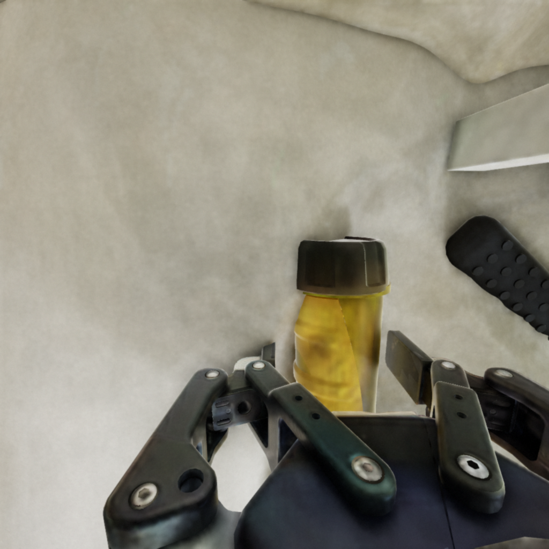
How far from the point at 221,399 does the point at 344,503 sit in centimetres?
5.6

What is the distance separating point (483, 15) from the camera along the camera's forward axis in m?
0.134

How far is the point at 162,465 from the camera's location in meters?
0.068

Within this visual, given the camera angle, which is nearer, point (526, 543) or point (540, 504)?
point (526, 543)

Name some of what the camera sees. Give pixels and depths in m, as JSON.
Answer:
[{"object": "black remote", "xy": [478, 259], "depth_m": 0.190}, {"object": "white chair", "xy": [504, 126], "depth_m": 0.142}]

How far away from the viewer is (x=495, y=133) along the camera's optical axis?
14.8cm

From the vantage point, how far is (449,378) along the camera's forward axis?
104 mm

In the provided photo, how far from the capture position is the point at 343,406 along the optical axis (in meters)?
0.138

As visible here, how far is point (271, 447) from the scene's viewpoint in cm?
9.5

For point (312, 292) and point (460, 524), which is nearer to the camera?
point (460, 524)

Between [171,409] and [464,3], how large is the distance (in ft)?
0.702

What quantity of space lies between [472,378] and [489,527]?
69 mm

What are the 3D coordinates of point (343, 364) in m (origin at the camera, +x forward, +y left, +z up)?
(0.135, -0.035, -0.045)

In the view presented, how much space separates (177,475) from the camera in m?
0.065

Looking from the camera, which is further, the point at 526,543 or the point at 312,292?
the point at 312,292

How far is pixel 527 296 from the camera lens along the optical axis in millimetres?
200

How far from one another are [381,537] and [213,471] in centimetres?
3.9

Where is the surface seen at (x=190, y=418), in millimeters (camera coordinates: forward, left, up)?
(83, 26, -45)
